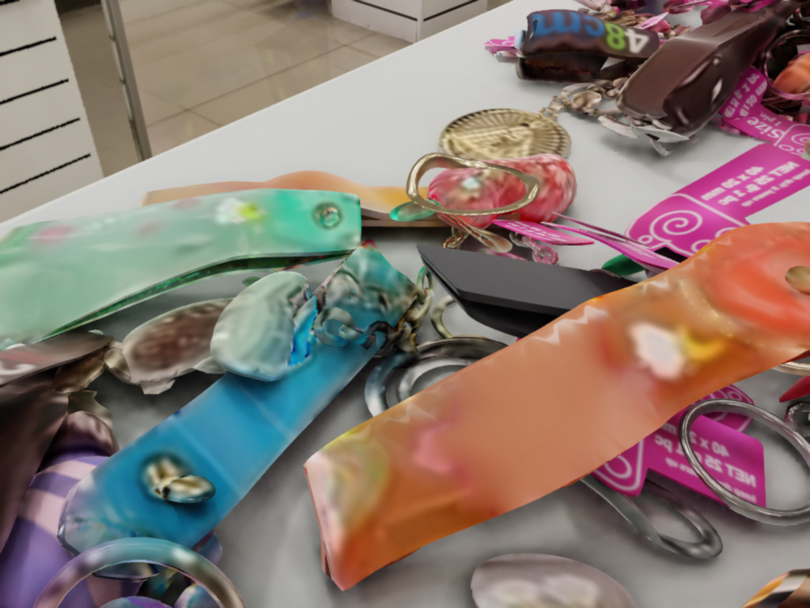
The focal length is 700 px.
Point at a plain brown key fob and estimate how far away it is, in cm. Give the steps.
Pixel: (685, 80)
Opposite edges: (685, 33), (737, 84)
Apparent size = √((737 - 685)² + (84 - 33)²) = 73 px
Real size ≈ 2.7 cm
Depth = focal length × real size / apparent size = 700 × 2.7 / 73 = 25.9 cm
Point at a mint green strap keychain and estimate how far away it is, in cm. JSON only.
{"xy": [93, 283], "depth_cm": 15.6}
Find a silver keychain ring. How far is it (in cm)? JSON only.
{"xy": [693, 452], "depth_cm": 13.9}
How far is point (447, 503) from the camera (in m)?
0.112
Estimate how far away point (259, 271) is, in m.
0.162
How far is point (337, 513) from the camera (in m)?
0.118
